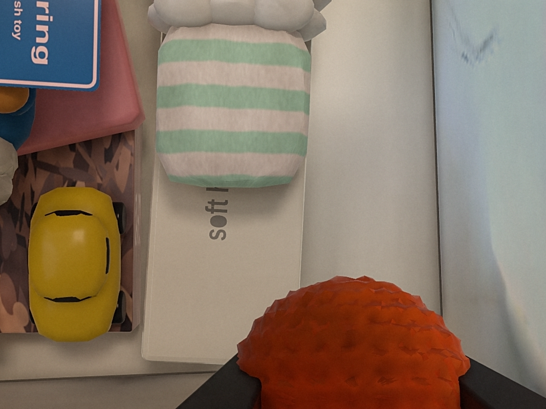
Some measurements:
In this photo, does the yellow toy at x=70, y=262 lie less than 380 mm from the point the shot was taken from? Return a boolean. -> true
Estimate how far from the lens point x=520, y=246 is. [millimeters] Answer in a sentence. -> Point x=520, y=246 has a depth from the camera of 182 mm.
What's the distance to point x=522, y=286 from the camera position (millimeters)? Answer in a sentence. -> Seen from the camera, point x=522, y=286 lies at a depth of 181 mm.
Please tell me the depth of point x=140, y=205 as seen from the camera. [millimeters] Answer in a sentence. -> Relative to the camera, point x=140, y=205 sits at a depth of 246 mm.
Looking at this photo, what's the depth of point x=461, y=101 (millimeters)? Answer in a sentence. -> From the lens, point x=461, y=101 is about 229 mm away.
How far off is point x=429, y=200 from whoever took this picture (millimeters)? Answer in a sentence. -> Point x=429, y=200 has a depth from the camera of 259 mm.
